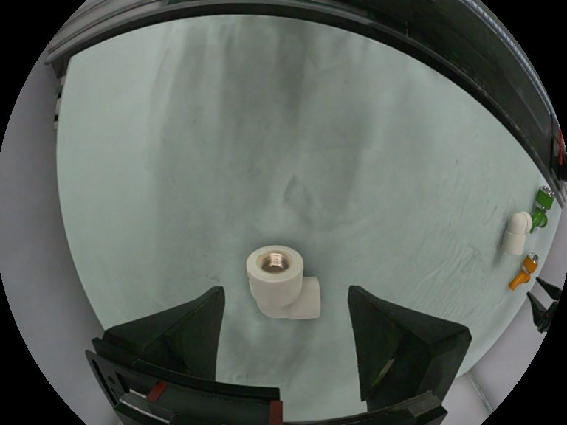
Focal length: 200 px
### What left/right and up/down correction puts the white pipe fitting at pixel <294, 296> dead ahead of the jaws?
0.005m to the right / 0.006m up

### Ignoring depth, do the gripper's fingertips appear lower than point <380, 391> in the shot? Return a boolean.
False

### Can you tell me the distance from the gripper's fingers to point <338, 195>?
Roughly 0.083m

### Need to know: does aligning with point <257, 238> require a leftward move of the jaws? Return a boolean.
True

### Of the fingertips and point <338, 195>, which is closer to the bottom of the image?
The fingertips

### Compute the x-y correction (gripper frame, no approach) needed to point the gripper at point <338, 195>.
0.035m to the right / 0.073m up

